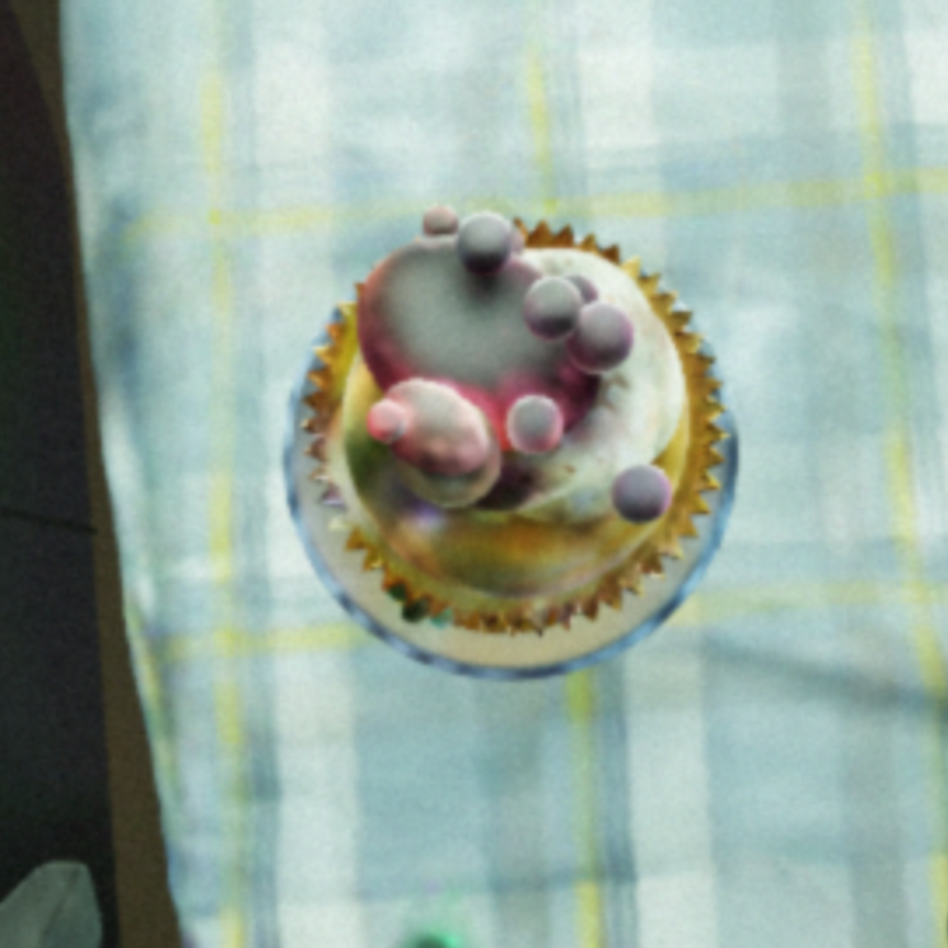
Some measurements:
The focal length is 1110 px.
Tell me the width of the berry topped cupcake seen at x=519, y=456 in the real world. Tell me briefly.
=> The estimated width of the berry topped cupcake seen at x=519, y=456 is 6.7 cm.
